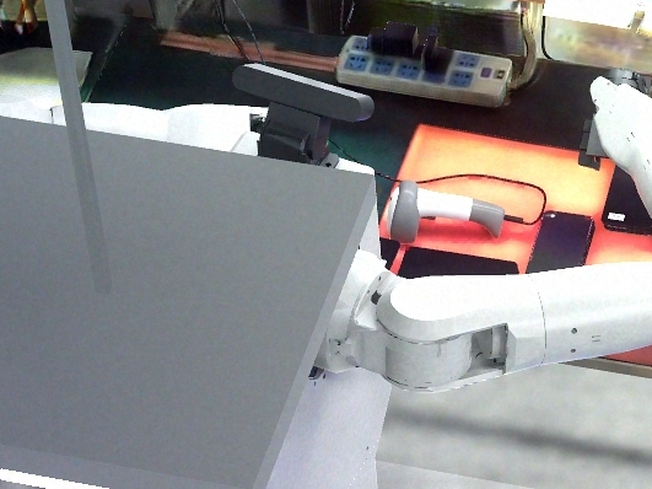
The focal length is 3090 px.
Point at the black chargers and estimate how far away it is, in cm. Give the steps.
Position in the image: (383, 41)
Edge pixels: (368, 35), (417, 41)
Size in pixels = √((417 − 368)² + (41 − 35)²) = 49 px
Real size ≈ 7.8 cm
Depth = focal length × real size / size in pixels = 3090 × 7.8 / 49 = 491.9 cm
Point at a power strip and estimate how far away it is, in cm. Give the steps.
Position in the image: (492, 71)
Edge pixels: (337, 58), (505, 83)
Size in pixels = √((505 − 337)² + (83 − 58)²) = 170 px
Real size ≈ 27.2 cm
Depth = focal length × real size / size in pixels = 3090 × 27.2 / 170 = 494.4 cm
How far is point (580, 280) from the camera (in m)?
3.796
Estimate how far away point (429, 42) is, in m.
4.833
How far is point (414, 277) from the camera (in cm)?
446.5
